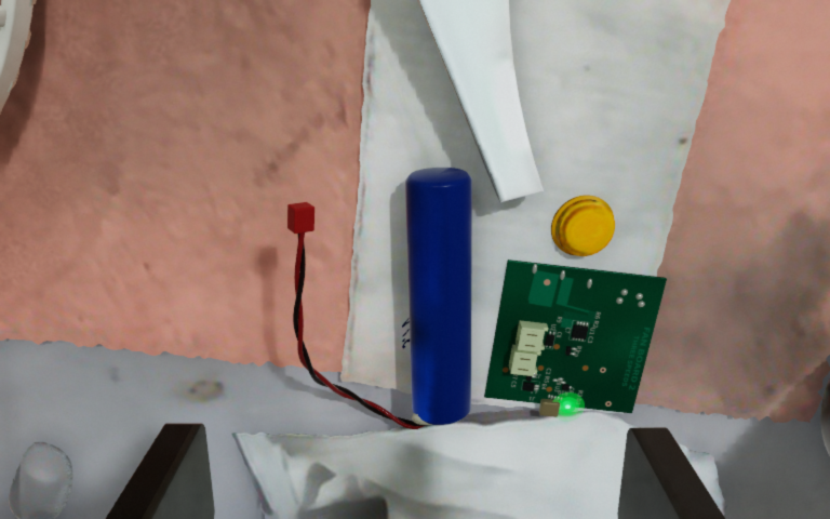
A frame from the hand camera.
How far are you from the blue battery? Measure from the fingertips. Report lengths in centimetres.
~6 cm
Which side of the fingers is the green circuit board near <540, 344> on, and how far over (centimetres)?
4 cm right
I need the offset from my fingertips to the round button cap near <596, 220> along my own left/right, up/down and forward/back axes. Report lengths in centimetres.
5 cm right, 3 cm up, 7 cm forward
Find the left/right offset of the small translucent container near <43, 493> relative to the tips of the gripper. Report lengths in centimetres.
13 cm left
Need to know: does aligning with pixel <703, 337> require a leftward move of the jaws?
No
